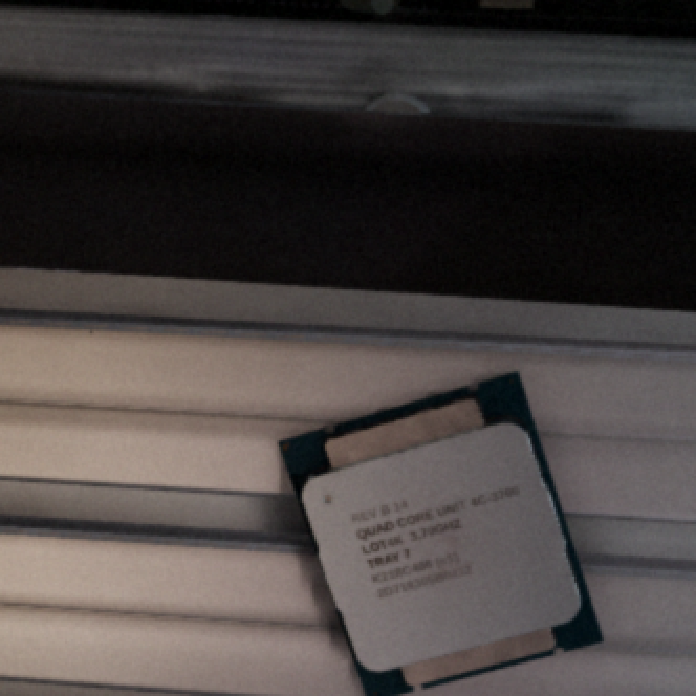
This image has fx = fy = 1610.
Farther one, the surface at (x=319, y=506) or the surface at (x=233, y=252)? The surface at (x=319, y=506)
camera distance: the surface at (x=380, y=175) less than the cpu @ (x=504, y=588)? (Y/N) Y
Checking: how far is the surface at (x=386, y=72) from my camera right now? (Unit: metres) 0.107 metres
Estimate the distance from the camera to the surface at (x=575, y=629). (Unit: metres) 0.293 metres
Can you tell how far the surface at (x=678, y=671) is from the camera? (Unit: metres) 0.295 metres
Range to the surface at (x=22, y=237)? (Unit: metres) 0.109 metres
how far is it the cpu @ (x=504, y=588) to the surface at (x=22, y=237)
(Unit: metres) 0.194 metres
